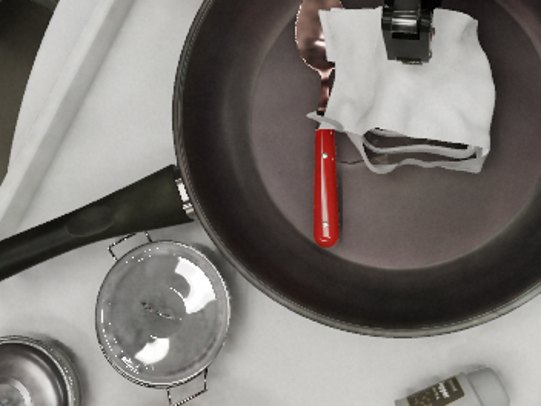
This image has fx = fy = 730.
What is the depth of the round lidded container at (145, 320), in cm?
49.7
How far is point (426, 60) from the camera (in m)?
0.415
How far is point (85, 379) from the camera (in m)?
0.551
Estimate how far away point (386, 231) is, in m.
0.532
